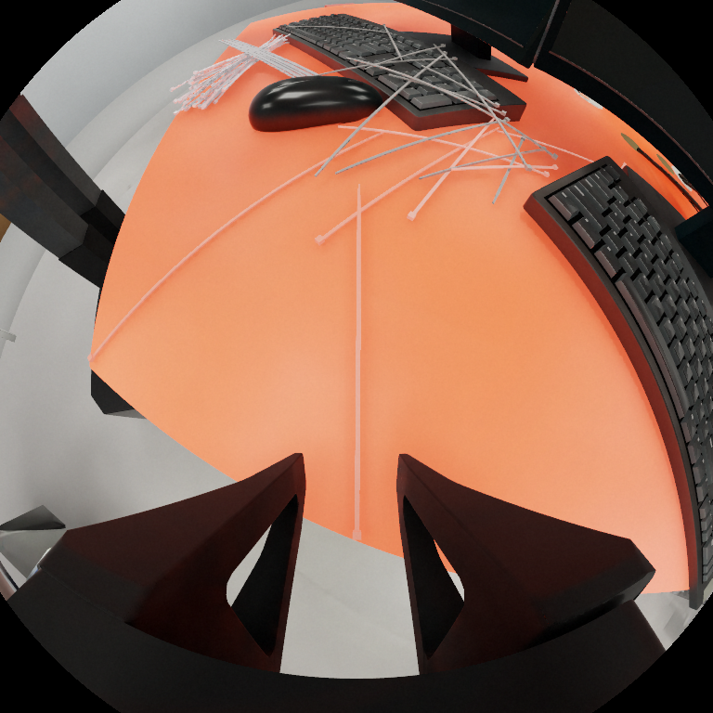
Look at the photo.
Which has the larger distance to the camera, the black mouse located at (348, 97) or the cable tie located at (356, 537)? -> I'd go with the black mouse.
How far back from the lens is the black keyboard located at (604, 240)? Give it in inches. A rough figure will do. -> Close to 5 in.
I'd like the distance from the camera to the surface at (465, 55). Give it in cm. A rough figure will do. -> Approximately 23 cm.
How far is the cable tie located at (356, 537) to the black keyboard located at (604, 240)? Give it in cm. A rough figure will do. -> About 22 cm apart.
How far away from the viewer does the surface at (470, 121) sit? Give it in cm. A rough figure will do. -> Its depth is about 19 cm.
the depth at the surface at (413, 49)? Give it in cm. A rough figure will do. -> It's about 20 cm away.
